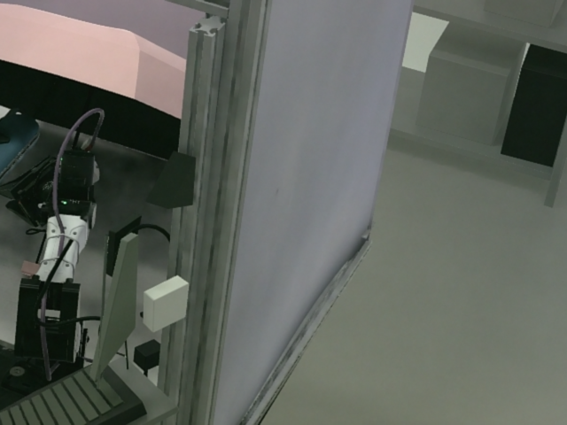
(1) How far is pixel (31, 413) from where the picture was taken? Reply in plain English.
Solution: Estimated at 6.3 feet.
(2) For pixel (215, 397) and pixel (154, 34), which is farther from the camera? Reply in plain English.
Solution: Pixel (154, 34) is more distant.
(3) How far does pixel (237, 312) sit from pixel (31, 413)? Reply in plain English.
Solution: roughly 1.5 feet
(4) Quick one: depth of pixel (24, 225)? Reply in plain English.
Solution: Around 9.6 feet.
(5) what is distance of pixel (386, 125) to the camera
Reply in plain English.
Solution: Around 9.6 feet.
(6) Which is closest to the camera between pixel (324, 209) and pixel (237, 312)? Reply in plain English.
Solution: Pixel (237, 312) is in front.
